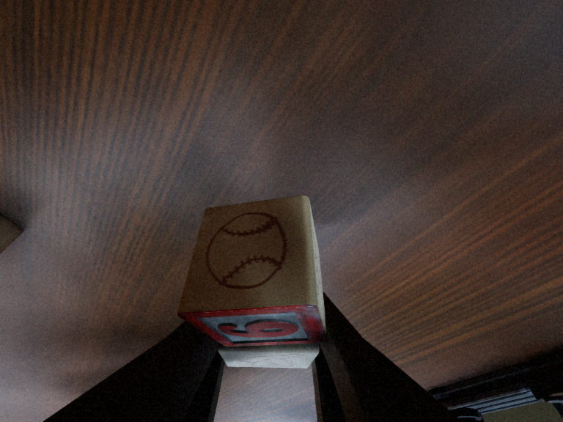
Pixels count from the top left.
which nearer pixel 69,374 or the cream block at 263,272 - the cream block at 263,272
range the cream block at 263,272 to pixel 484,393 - 35.0 centimetres
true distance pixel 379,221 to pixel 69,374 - 34.5 centimetres
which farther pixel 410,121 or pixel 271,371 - pixel 271,371
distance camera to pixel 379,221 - 12.6 centimetres
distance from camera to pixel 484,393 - 26.7 centimetres
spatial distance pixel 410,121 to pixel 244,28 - 6.5 centimetres
